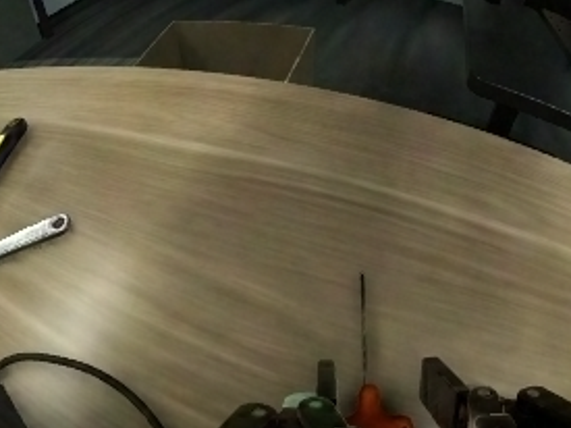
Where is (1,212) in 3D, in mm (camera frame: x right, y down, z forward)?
(-242, -8, 251)

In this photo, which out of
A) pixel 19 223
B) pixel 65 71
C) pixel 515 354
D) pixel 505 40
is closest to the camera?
pixel 515 354

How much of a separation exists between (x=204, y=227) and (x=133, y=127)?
0.142 meters

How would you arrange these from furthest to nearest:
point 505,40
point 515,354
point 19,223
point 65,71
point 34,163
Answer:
point 65,71 → point 505,40 → point 34,163 → point 19,223 → point 515,354

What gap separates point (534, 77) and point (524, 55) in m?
0.065

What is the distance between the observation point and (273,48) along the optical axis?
934 millimetres

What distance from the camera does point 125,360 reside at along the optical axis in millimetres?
175

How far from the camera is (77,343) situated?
181 mm

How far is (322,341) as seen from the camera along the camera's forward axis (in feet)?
0.590

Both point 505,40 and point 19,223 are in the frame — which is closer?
point 19,223

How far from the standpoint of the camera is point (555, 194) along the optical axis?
0.805ft

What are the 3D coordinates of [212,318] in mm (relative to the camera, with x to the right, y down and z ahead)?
(-40, 55, 190)

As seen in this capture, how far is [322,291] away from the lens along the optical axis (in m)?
0.198

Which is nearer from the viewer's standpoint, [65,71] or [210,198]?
[210,198]

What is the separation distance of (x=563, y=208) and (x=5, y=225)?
0.447 metres

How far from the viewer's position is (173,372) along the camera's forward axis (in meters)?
0.171

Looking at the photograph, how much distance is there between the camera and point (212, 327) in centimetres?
18.7

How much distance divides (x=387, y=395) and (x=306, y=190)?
14.1cm

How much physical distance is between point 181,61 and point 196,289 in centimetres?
102.8

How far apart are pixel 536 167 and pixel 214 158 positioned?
0.873 ft

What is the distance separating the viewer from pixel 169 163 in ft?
0.891

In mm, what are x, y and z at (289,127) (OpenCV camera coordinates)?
(3, -69, 293)

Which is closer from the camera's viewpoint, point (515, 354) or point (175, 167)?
point (515, 354)
